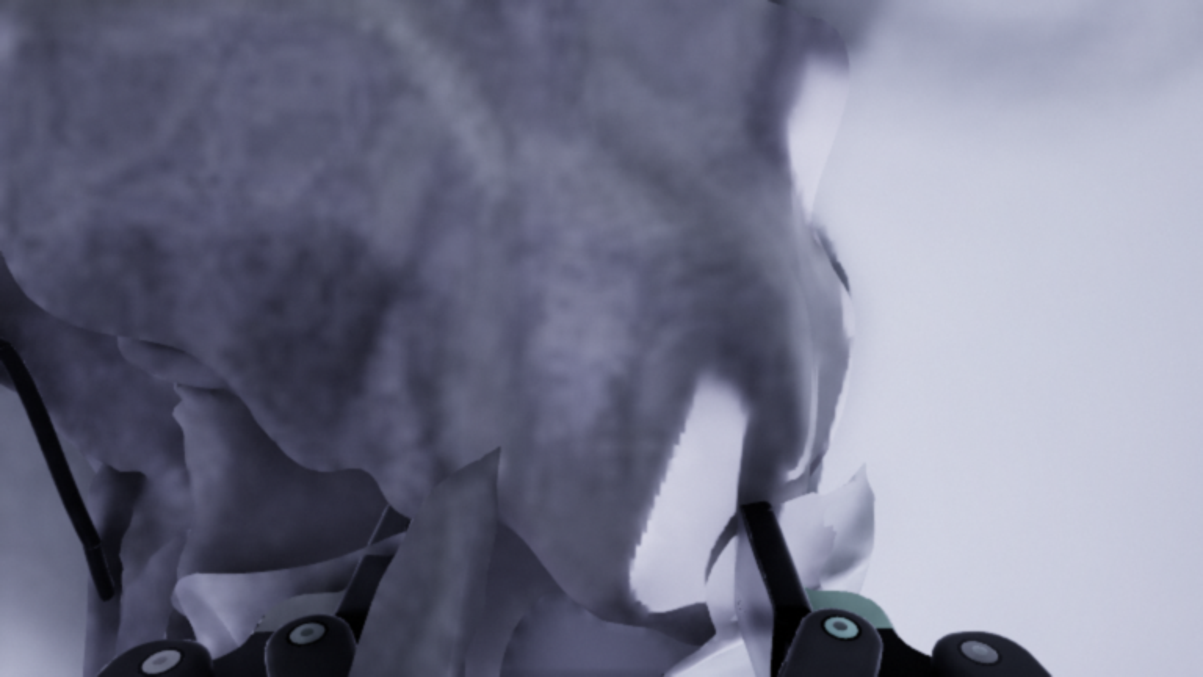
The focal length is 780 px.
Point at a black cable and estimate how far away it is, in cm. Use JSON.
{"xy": [13, 362], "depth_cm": 16.9}
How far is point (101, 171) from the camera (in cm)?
11.4
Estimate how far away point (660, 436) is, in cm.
14.1
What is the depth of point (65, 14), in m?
0.127
